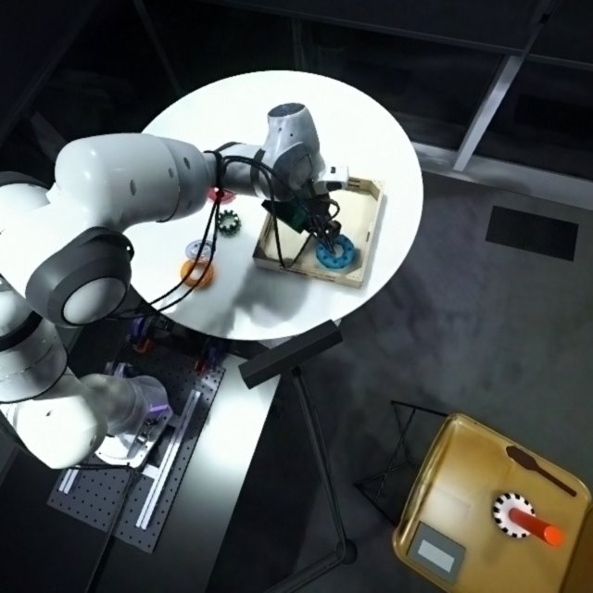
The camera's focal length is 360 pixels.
Tell me the distance from the viewpoint to the point at (211, 269). (Unit: cm) 94.0 cm.
The chair at pixel (443, 488) is how far from the dark brown spatula at pixel (529, 463), in cm? 25.4 cm.
Guess how far the blue donut toy at pixel (329, 263) is from the lens. (Unit: cm) 88.8 cm.
What's the range from the camera to the stacking post at pixel (512, 519), in cm? 94.7 cm.
